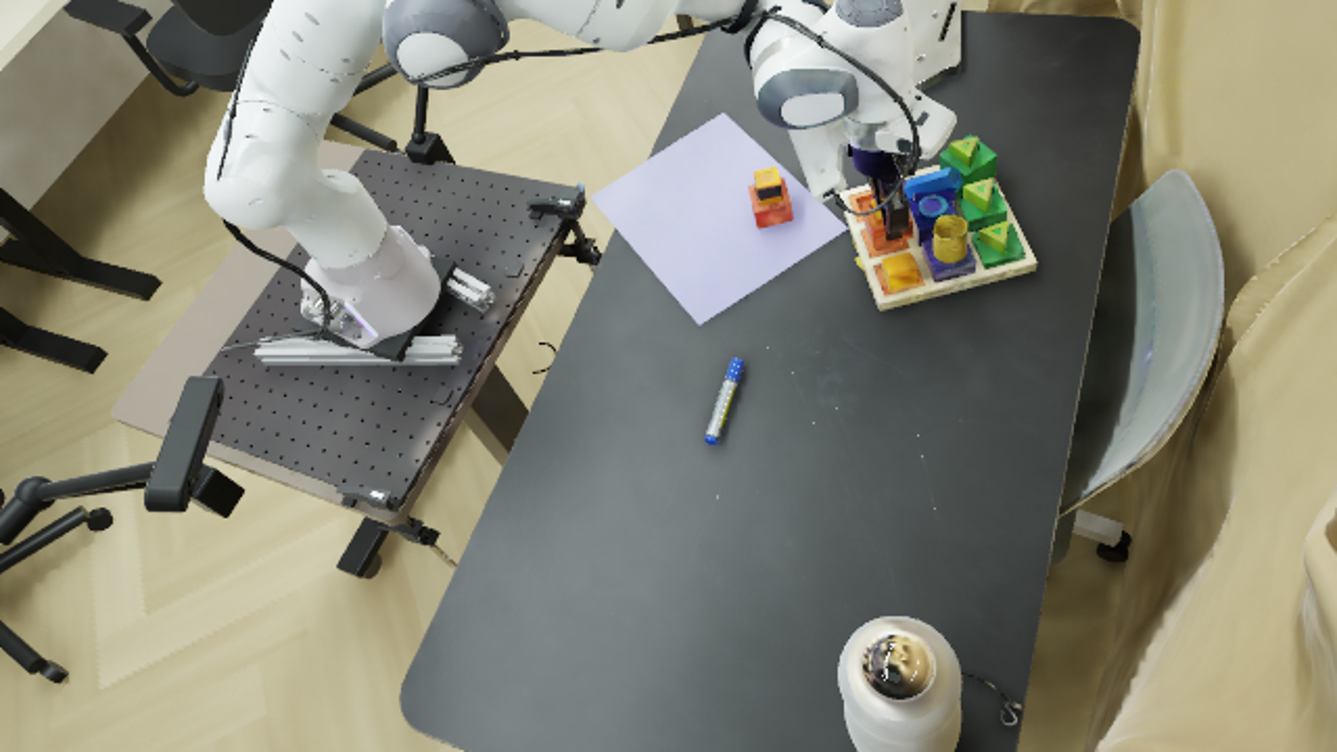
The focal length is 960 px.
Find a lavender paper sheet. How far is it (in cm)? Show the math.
Position in the image: (698, 199)
Edges: (645, 261), (785, 169)
Span in pixels = sqrt((785 - 645)**2 + (261 - 169)**2) = 168 px
Real span ~ 25.9 cm
Distance = focal length * real span / span in pixels = 960 * 25.9 / 168 = 148.0 cm
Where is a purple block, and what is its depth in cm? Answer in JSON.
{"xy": [968, 266], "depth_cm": 125.3}
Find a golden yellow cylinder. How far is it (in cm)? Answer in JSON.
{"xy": [945, 245], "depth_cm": 122.8}
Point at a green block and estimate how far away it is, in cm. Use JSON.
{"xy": [1014, 249], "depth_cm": 126.3}
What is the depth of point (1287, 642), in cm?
79.4
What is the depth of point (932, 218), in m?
1.28
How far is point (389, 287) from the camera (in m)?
1.34
